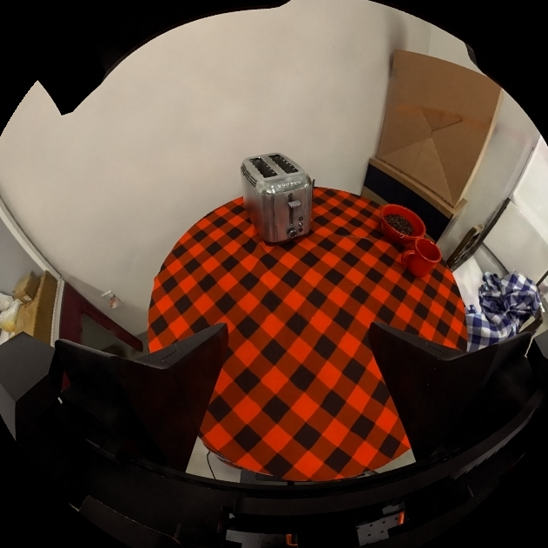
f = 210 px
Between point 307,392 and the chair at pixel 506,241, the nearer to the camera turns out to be point 307,392.
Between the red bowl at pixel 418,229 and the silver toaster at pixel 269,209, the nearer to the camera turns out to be the silver toaster.
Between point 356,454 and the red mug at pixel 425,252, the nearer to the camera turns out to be point 356,454.
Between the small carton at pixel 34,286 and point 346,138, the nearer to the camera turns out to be the small carton at pixel 34,286.
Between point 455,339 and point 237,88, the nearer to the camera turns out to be point 455,339.
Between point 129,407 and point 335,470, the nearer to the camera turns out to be point 129,407.
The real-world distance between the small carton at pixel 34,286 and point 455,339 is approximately 136.5 centimeters.
